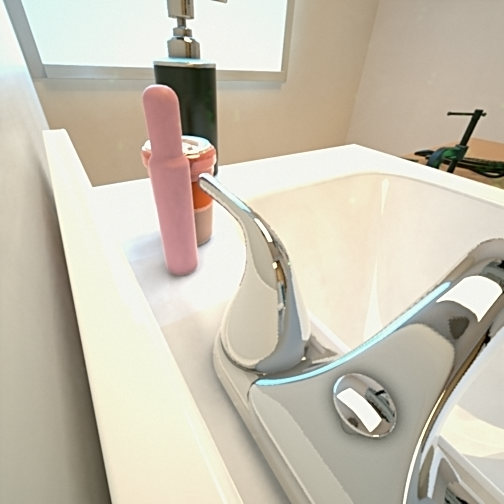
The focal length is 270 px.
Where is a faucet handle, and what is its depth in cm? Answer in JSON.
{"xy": [263, 343], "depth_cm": 10.5}
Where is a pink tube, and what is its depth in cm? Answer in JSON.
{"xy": [178, 233], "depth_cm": 16.3}
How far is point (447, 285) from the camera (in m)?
0.10
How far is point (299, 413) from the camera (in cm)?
9.2
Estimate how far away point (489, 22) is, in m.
1.40
